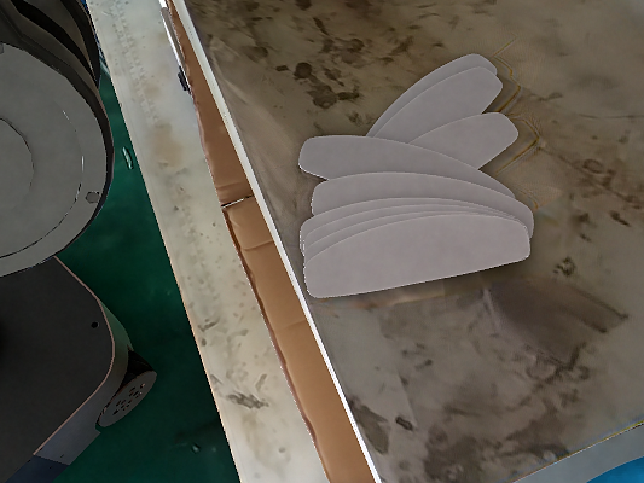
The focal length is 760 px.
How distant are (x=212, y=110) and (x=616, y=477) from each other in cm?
55.3

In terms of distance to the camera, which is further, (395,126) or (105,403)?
(105,403)

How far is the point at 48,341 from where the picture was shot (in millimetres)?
1316

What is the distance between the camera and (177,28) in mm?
886

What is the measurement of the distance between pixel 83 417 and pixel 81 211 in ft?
3.95

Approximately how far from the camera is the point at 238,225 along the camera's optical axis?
2.656 feet

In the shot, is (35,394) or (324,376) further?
(35,394)

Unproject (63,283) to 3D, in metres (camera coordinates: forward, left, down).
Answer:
(1.354, 0.456, 0.074)

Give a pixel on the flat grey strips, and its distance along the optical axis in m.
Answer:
(457,238), 0.486 m

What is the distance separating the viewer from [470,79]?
537 millimetres

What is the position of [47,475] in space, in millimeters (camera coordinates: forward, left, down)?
(1370, 489, 417)

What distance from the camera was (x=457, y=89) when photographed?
0.53 meters

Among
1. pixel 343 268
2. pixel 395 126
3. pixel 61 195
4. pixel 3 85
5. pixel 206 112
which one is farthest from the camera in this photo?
pixel 206 112

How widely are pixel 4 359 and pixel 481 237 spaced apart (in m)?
1.06

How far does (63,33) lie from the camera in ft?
0.69

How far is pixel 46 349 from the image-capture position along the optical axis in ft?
4.30

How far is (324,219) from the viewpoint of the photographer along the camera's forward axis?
0.49 m

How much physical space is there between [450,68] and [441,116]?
0.04 metres
